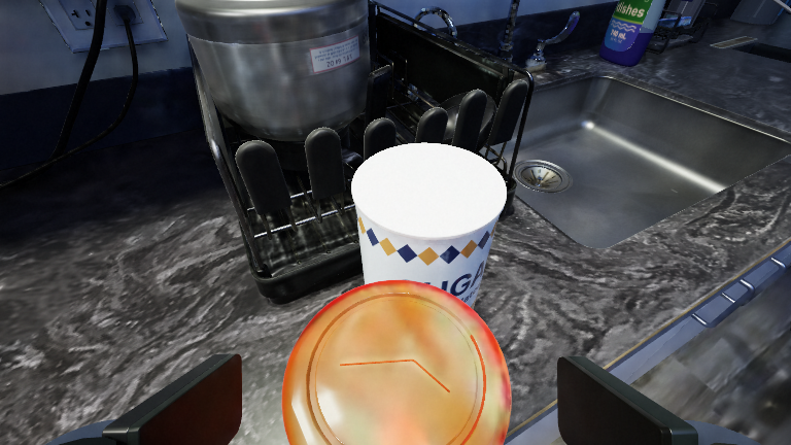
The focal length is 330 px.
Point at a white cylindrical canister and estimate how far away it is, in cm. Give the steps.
Location: (453, 218)
Edges: (354, 202), (494, 234)
Span in pixels = √((494 − 354)² + (234 − 202)²) = 144 px
Real span ≈ 6.7 cm
Depth = focal length × real span ÷ span in pixels = 330 × 6.7 ÷ 144 = 15.4 cm
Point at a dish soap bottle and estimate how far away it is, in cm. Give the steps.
Location: (631, 45)
Edges: (610, 20), (651, 36)
Span in pixels = √((651 − 610)² + (36 − 20)²) = 44 px
Real span ≈ 10.0 cm
Depth = focal length × real span ÷ span in pixels = 330 × 10.0 ÷ 44 = 75.0 cm
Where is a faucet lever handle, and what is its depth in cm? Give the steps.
Location: (570, 24)
Edges: (537, 49), (579, 17)
Span in pixels = √((579 − 537)² + (49 − 17)²) = 53 px
Real span ≈ 12.2 cm
Depth = focal length × real span ÷ span in pixels = 330 × 12.2 ÷ 53 = 76.0 cm
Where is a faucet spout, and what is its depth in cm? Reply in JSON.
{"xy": [514, 6], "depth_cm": 64.0}
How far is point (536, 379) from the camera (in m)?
0.27
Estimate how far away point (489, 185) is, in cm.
16.1
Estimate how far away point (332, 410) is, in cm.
9.7
